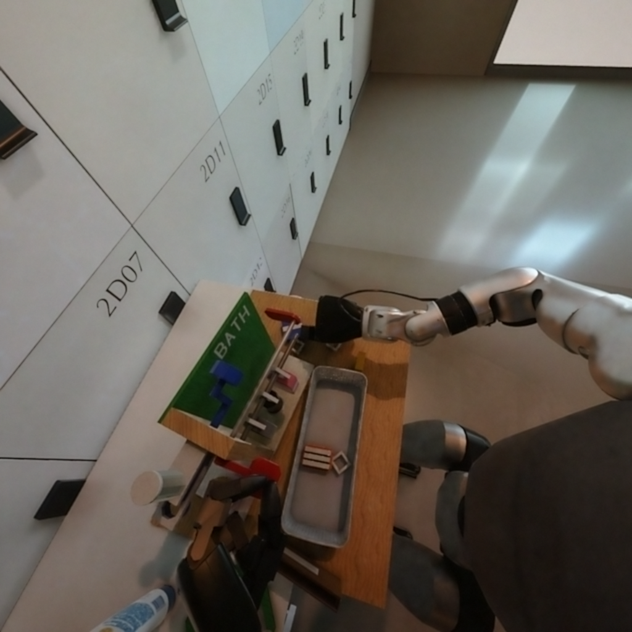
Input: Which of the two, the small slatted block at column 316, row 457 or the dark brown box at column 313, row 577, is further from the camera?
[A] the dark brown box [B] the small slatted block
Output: B
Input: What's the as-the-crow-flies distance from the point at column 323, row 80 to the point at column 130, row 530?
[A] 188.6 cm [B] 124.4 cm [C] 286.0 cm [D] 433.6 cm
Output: A
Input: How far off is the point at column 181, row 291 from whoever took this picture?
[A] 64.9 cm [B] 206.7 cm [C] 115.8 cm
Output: A
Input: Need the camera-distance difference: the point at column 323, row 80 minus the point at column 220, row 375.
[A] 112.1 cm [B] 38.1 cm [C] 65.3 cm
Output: A
